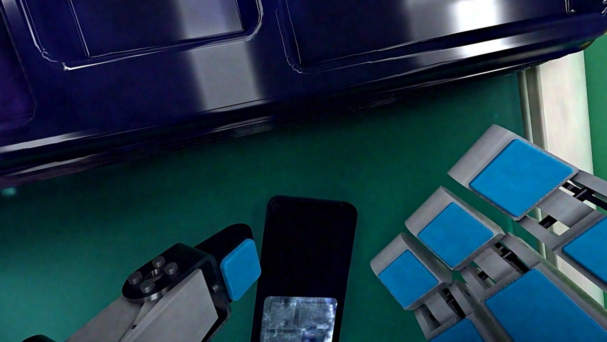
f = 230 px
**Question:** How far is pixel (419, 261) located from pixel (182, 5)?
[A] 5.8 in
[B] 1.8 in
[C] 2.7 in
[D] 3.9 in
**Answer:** A

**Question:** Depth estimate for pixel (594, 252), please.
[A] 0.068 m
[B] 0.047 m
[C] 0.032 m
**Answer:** A

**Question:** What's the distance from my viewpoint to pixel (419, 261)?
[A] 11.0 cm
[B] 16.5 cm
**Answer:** A

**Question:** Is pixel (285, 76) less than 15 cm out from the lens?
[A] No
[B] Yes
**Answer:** B

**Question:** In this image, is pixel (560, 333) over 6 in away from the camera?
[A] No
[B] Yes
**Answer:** A

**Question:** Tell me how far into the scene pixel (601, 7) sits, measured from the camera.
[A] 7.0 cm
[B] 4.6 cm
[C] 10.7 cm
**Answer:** C

